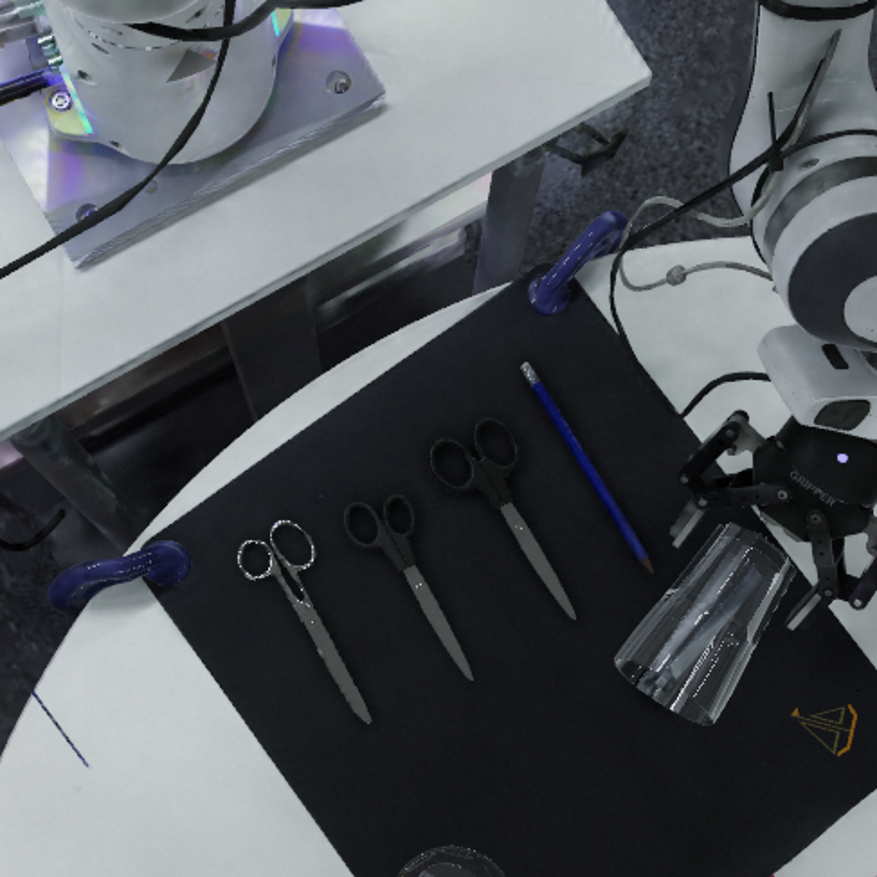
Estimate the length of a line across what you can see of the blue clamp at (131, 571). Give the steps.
Actual span ≈ 10.1 cm
Edge pixels: (49, 601), (188, 552)
Span in the image = √((188 - 49)² + (601 - 552)²) = 147 px
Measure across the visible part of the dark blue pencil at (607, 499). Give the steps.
Actual span ≈ 17.4 cm
Edge pixels: (524, 364), (654, 576)
Span in the image = √((654 - 524)² + (576 - 364)²) = 249 px
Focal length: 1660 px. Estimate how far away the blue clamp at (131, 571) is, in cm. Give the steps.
Depth = focal length · actual span / span in the image = 1660 · 10.1 / 147 = 114.1 cm
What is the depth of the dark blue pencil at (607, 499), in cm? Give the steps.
Depth = focal length · actual span / span in the image = 1660 · 17.4 / 249 = 116.0 cm
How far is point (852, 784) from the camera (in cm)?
112.6
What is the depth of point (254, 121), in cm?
114.0
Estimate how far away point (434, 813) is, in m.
1.12
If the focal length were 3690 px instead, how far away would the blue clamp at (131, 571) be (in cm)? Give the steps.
Depth = focal length · actual span / span in the image = 3690 · 10.1 / 147 = 253.5 cm
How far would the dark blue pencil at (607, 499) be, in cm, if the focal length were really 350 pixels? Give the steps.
Depth = focal length · actual span / span in the image = 350 · 17.4 / 249 = 24.5 cm
